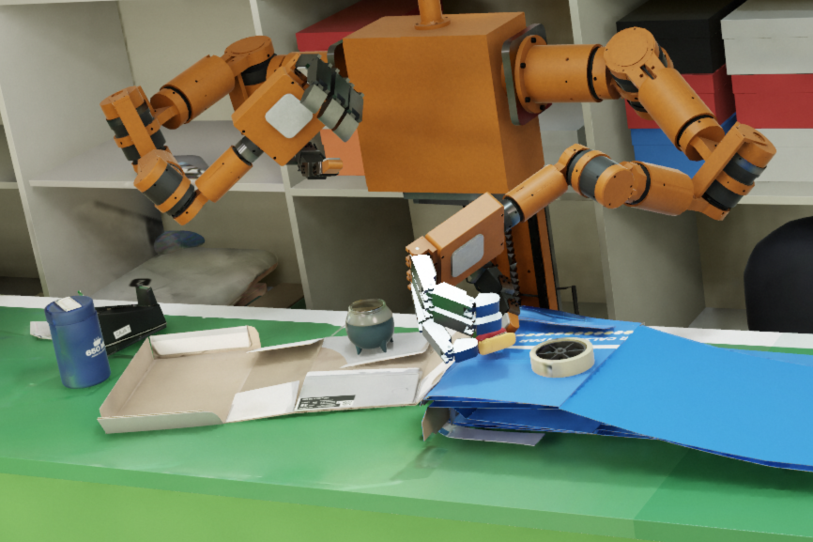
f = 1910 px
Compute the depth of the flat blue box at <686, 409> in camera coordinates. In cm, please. 266
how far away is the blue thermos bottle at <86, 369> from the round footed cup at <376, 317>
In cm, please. 51
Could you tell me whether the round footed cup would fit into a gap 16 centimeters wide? Yep.
